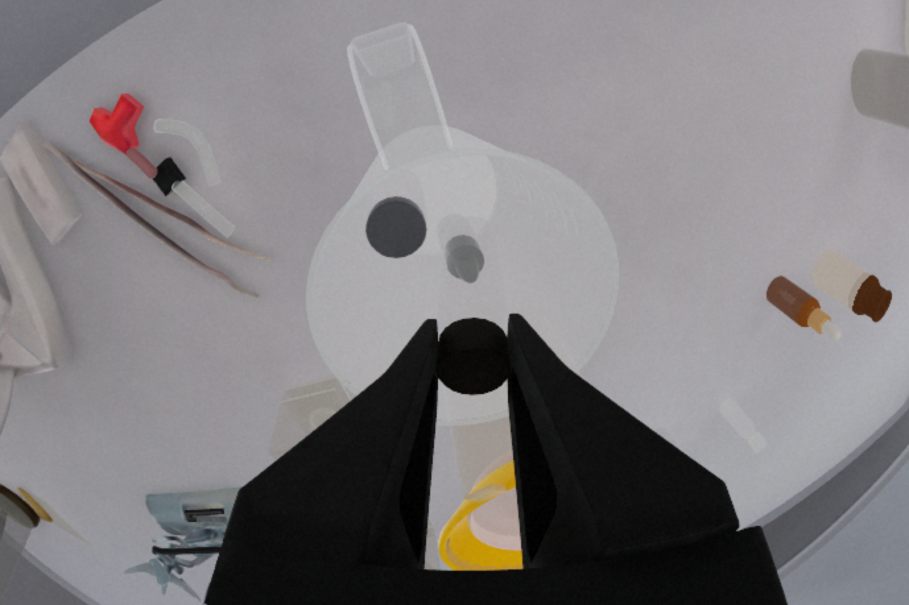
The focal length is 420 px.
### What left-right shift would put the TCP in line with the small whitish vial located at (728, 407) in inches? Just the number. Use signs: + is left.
-10.6

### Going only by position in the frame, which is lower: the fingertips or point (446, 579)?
point (446, 579)

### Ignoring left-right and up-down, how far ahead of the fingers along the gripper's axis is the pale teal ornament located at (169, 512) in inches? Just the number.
1.0

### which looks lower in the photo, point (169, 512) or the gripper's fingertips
point (169, 512)

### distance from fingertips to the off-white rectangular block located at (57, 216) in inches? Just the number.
11.1

